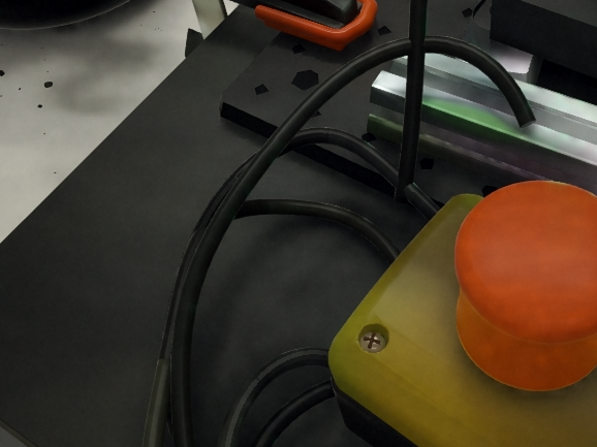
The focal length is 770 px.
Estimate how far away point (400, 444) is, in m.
0.212
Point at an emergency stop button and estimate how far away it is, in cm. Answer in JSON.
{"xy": [534, 234], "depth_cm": 15.8}
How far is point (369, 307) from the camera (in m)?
0.202
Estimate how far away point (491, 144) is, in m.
0.259
